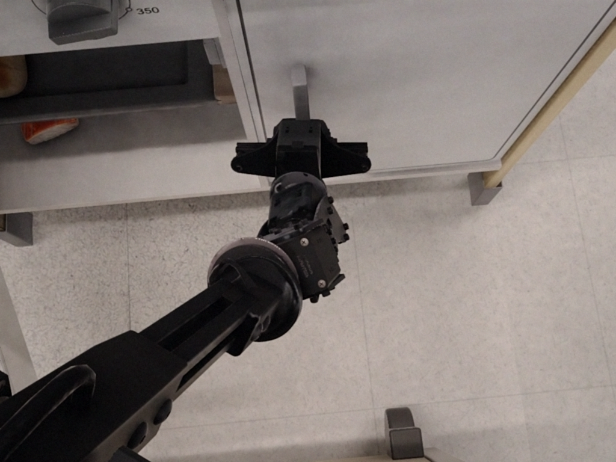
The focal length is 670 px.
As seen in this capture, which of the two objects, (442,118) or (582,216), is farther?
(582,216)

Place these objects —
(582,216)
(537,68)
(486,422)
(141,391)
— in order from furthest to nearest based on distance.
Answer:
(582,216)
(486,422)
(537,68)
(141,391)

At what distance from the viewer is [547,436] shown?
2.719ft

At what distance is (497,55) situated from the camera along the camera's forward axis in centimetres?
49.8

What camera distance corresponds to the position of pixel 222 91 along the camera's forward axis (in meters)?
0.59

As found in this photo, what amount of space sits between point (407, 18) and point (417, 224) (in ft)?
1.58

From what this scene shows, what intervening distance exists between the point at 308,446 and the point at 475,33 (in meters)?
0.56

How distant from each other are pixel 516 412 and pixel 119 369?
74.1 cm

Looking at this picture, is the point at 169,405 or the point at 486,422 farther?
the point at 486,422

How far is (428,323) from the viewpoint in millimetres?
863

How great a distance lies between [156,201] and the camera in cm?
90.6

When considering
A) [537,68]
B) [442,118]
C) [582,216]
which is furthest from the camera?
[582,216]

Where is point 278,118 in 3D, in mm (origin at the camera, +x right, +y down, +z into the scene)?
(-25, -96, 574)

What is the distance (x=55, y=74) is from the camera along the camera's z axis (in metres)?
0.61

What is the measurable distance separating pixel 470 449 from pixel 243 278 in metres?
0.63

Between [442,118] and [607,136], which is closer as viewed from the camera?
[442,118]

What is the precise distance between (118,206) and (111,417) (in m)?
0.77

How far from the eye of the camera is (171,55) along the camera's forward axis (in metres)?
0.62

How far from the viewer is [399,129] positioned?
2.052 ft

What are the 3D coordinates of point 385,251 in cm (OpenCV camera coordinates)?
(10.3, 2.7, 88.5)

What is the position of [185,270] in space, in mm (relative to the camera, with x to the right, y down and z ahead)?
(-161, 52, 884)

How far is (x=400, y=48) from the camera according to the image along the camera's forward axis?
0.47 metres

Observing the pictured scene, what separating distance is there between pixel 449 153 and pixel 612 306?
0.34m
